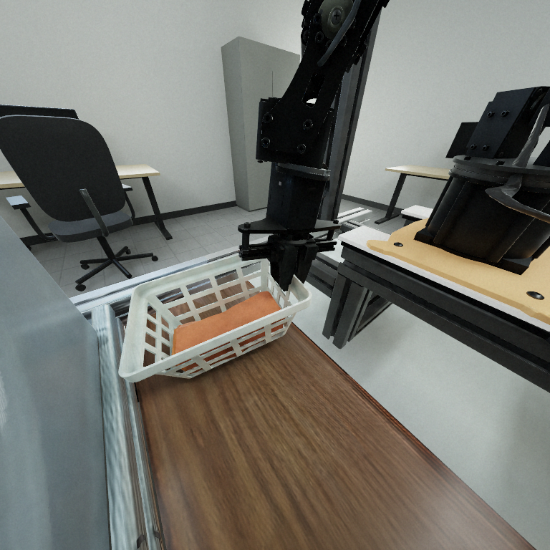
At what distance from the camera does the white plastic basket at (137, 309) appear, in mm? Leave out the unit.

177

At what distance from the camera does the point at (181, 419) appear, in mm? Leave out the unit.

162

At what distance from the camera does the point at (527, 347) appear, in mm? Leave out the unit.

140

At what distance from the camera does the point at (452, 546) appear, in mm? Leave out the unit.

114

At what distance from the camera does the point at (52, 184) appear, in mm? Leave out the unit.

1141

